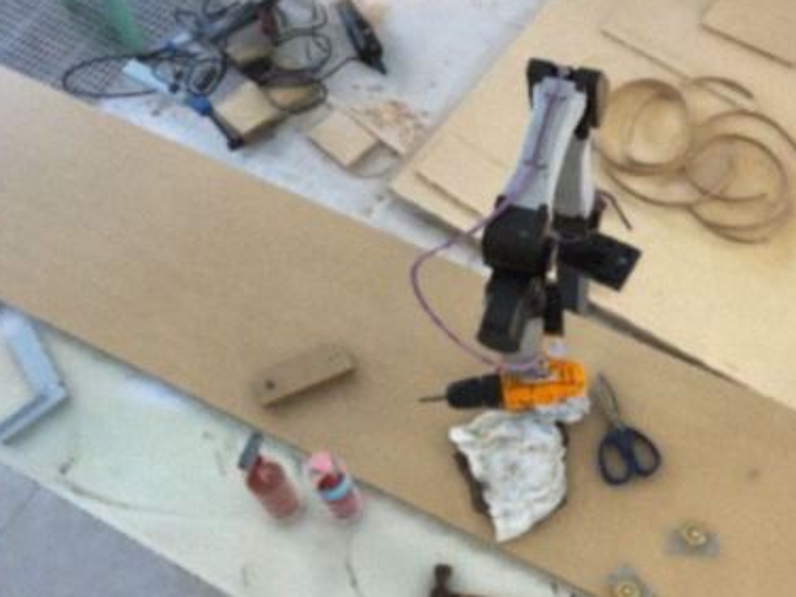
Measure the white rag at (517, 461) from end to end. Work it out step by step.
Real size ≈ 17.8 cm
Endpoints: (494, 410), (544, 517)
Apparent size = √((544 − 494)² + (517 − 410)²) = 118 px
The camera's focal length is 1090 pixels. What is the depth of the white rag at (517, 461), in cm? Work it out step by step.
Depth = focal length × real size / apparent size = 1090 × 17.8 / 118 = 164.4 cm
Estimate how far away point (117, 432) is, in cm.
168.7
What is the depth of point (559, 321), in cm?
143.3
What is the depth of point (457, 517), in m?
1.586
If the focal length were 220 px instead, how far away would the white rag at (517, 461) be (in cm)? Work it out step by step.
Depth = focal length × real size / apparent size = 220 × 17.8 / 118 = 33.2 cm
